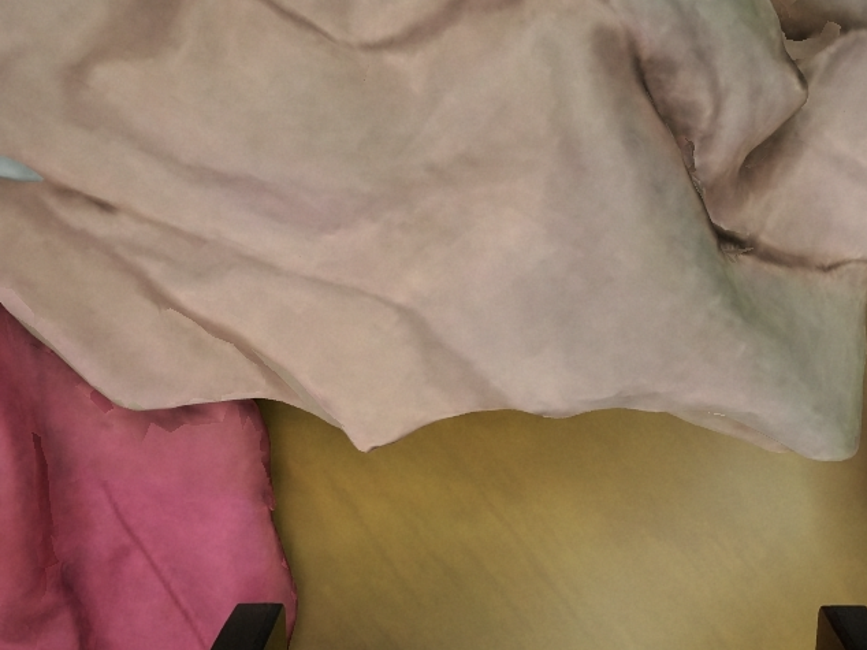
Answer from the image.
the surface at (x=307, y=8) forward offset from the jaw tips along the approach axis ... 6.6 centimeters.
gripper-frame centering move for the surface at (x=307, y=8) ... Left 4.7 centimeters; up 9.8 centimeters.
